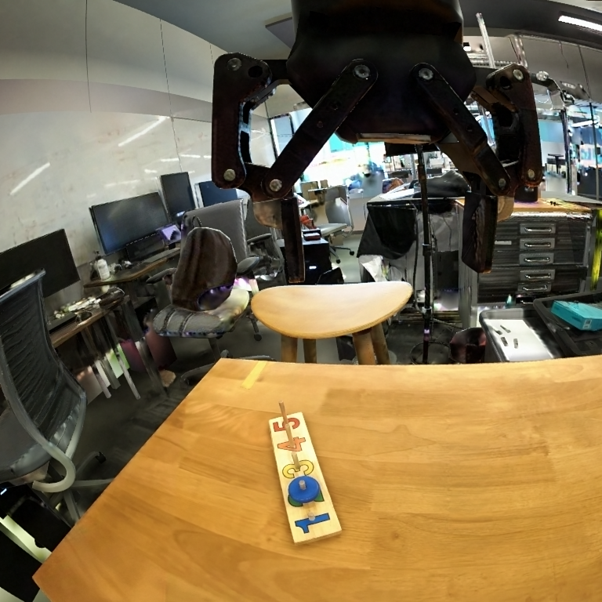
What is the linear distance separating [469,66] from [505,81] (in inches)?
0.76

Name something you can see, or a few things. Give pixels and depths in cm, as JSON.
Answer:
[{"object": "blue disc", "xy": [310, 487], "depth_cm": 31.7}, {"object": "stool", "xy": [356, 317], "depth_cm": 67.3}, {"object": "brown backpack", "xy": [200, 259], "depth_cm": 144.5}]

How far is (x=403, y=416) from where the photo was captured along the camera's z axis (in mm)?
425

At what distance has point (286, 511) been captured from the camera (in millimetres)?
310

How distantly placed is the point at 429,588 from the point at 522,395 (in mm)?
335

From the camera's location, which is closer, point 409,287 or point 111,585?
point 111,585

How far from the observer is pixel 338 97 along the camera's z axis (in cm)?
9.6

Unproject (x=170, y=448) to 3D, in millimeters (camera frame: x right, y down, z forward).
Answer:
(-213, 241, 429)

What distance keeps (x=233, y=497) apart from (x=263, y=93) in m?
0.419

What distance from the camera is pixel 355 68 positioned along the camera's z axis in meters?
0.091

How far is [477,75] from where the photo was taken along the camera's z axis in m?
0.095

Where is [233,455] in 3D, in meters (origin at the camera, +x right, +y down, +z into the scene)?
(-0.101, 0.229, 0.407)

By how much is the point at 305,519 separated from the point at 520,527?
0.248 meters

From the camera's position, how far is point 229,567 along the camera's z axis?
0.789 ft

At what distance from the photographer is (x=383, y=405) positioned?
0.457 m

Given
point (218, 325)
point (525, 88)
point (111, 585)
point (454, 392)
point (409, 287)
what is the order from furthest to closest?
1. point (218, 325)
2. point (409, 287)
3. point (454, 392)
4. point (111, 585)
5. point (525, 88)

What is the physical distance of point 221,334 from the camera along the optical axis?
142.4 centimetres

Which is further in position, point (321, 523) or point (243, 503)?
point (243, 503)
